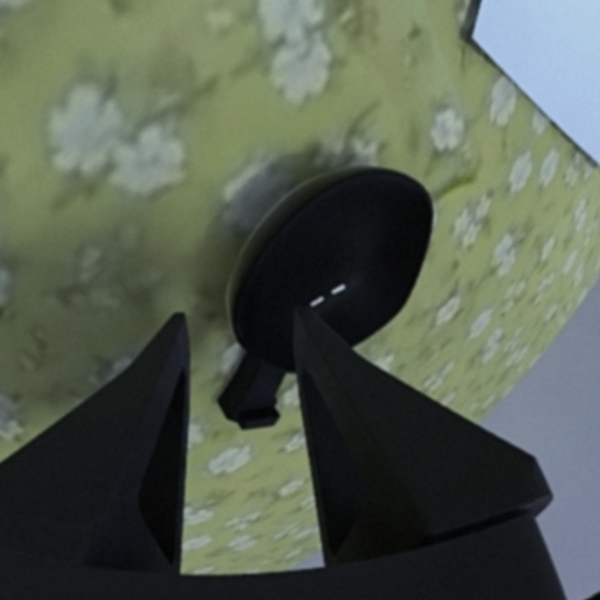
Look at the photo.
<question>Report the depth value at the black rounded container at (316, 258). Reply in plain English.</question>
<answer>Depth: 14.2 cm.</answer>
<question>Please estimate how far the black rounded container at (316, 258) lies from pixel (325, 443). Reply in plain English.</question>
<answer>It comes to 6.4 cm.</answer>
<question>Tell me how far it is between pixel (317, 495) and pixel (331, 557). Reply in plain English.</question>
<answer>Around 1.6 cm.</answer>
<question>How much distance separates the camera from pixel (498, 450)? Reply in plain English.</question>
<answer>Estimated at 5.3 cm.</answer>
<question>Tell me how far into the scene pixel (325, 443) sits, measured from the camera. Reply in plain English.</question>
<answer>It's roughly 9.9 cm from the lens.</answer>
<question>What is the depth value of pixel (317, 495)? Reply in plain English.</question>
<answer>About 9.7 cm.</answer>
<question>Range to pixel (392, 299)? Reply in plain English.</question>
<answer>Somewhere near 15.5 cm.</answer>
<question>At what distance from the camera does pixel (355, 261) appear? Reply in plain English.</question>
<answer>Looks like 15.2 cm.</answer>
